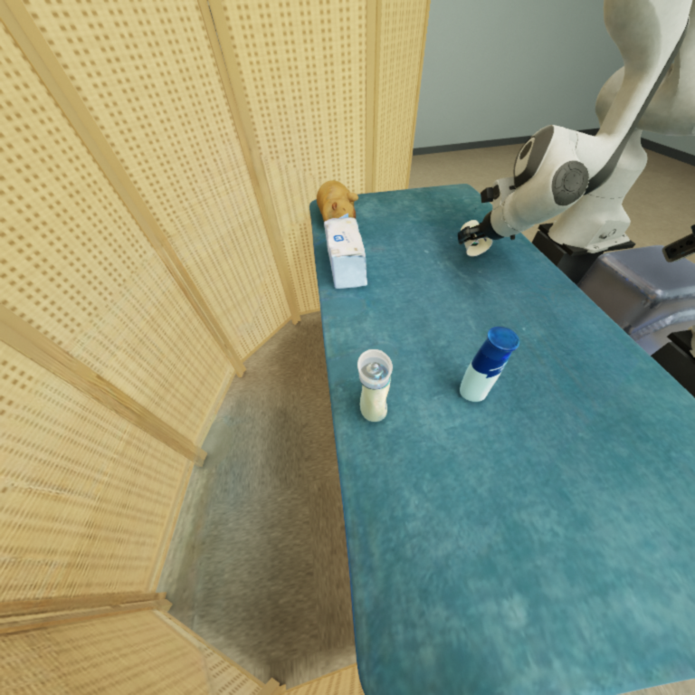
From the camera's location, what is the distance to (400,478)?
1.509 feet

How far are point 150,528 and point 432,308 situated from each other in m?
1.161

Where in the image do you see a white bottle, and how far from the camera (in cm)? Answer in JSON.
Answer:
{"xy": [375, 399], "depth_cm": 45.7}

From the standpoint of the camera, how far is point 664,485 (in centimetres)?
43.7

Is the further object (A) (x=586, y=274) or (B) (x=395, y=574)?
(A) (x=586, y=274)

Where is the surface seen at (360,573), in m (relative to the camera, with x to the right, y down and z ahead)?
(0.018, 0.315, 0.385)

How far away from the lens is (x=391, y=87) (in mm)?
1126

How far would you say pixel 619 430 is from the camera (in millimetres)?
495

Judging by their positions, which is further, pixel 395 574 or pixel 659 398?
pixel 659 398

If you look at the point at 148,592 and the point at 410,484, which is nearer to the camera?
the point at 410,484

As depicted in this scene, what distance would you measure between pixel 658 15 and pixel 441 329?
57.2 cm

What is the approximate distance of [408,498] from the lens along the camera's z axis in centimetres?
44.1

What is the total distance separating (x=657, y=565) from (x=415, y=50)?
1.780 metres

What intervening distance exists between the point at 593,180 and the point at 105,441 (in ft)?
4.432

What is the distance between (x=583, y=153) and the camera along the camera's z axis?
0.525 metres

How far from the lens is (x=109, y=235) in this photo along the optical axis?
0.789 metres

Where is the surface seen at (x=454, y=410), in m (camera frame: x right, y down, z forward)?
(0.207, 0.121, 0.532)

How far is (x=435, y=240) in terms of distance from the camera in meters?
0.916
